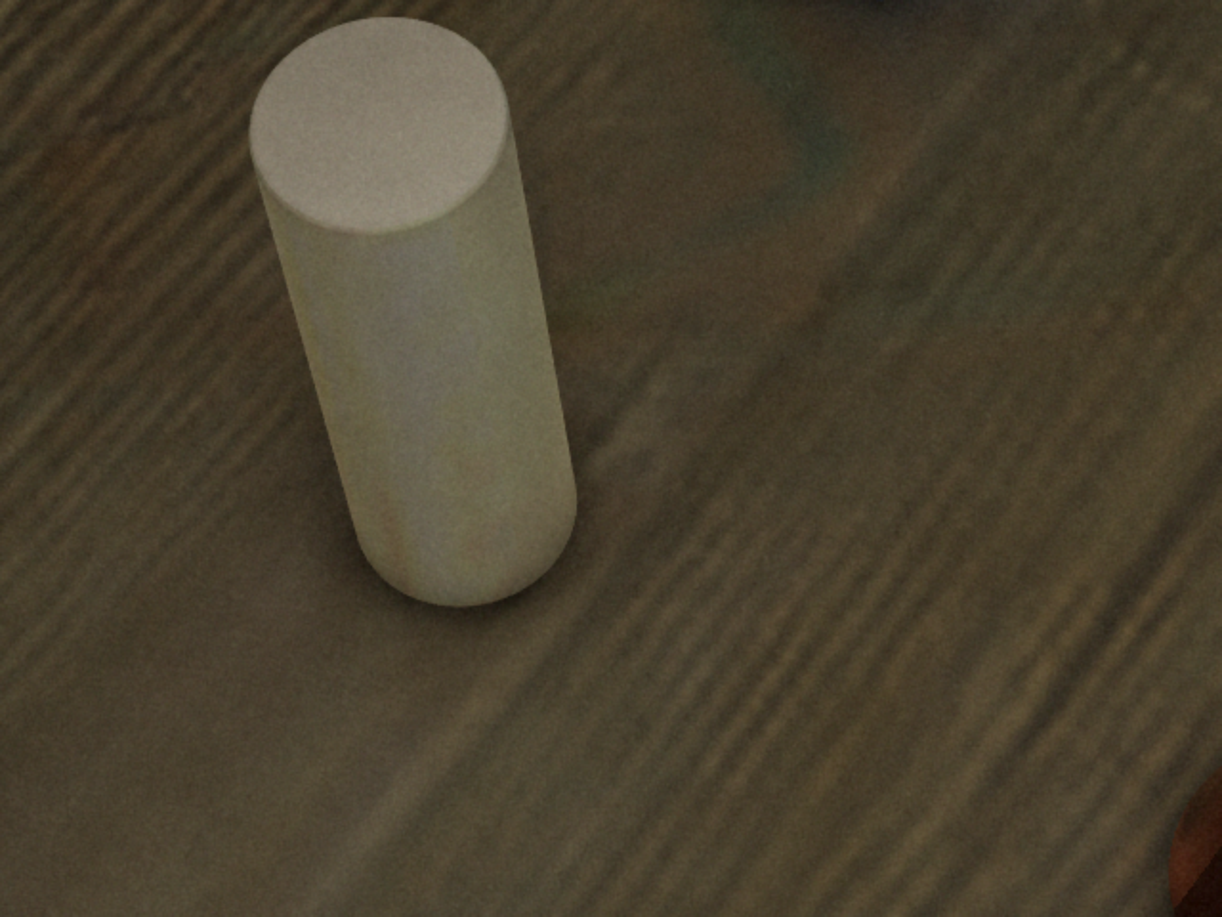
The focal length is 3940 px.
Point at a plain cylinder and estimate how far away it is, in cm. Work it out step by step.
Location: (472, 392)
Edges: (303, 344), (538, 280)
Size in pixels = √((538 − 303)² + (344 − 280)²) = 244 px
Actual size ≈ 2.9 cm
Depth = focal length × actual size ÷ size in pixels = 3940 × 2.9 ÷ 244 = 46.8 cm
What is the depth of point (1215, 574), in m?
0.506
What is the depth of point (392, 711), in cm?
50.5
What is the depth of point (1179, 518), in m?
0.510
